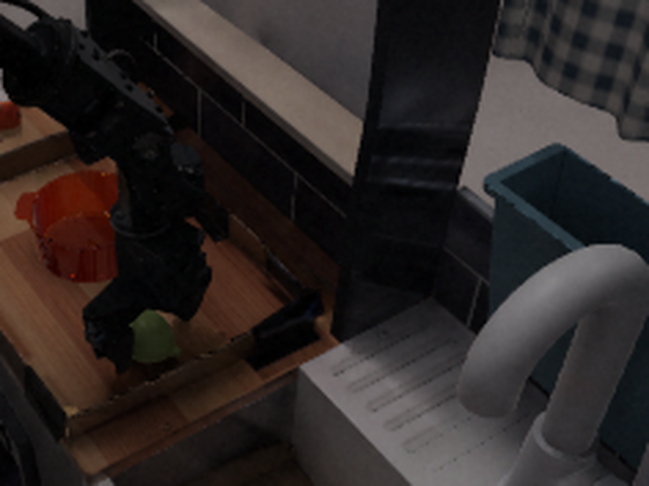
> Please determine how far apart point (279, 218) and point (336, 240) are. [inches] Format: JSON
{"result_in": 2.4}
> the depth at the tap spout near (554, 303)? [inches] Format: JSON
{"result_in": 18.9}
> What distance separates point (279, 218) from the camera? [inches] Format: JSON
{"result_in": 32.7}
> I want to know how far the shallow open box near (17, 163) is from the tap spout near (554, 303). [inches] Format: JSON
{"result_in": 19.6}
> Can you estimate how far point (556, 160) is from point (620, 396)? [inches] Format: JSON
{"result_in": 5.1}
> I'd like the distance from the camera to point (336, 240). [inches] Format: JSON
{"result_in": 31.0}
